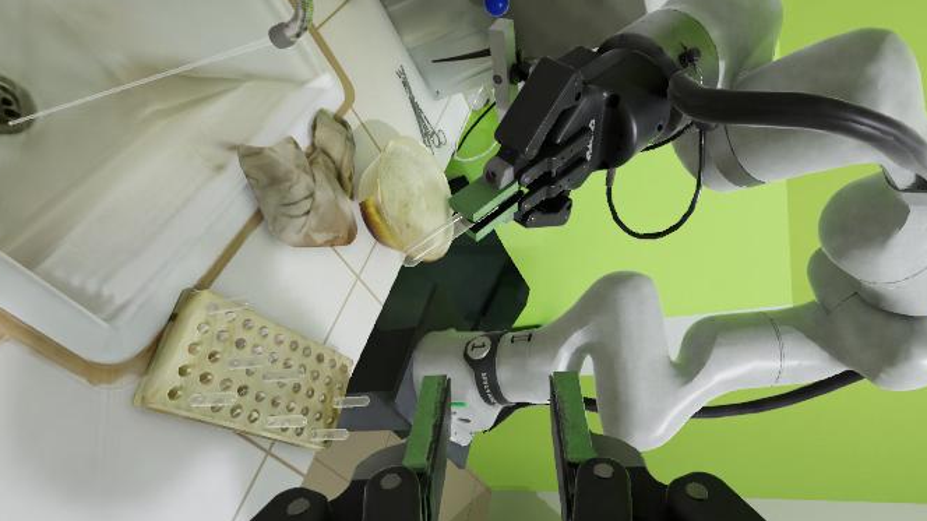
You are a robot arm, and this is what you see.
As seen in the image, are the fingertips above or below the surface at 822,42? below
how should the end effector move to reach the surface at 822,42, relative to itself 23.4 centimetres right; 11.0 centimetres up; 26.9 centimetres forward
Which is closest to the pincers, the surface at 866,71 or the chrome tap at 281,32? the surface at 866,71
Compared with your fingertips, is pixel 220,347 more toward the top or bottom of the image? top
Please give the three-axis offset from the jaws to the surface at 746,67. 20.4 centimetres right; 9.2 centimetres up; 32.1 centimetres forward
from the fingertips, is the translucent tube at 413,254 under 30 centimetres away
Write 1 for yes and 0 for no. 1
